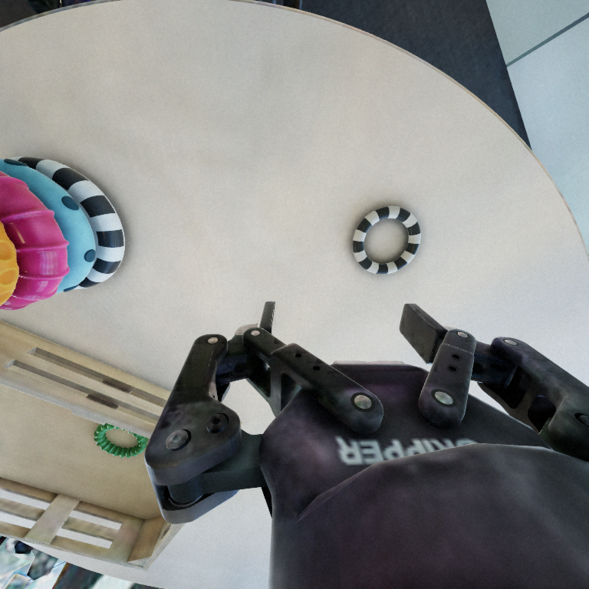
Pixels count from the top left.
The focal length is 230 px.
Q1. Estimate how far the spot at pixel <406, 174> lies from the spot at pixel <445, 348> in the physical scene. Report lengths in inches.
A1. ~6.5 in

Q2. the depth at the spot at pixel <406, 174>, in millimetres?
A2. That's 199 mm.

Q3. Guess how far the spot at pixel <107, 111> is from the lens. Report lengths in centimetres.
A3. Maybe 18.0 cm.

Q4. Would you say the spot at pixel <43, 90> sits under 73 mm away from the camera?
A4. Nope.

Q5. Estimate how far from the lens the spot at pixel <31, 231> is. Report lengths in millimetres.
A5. I'd estimate 139 mm.

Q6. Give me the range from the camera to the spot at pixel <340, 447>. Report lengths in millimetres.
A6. Somewhere near 63 mm.

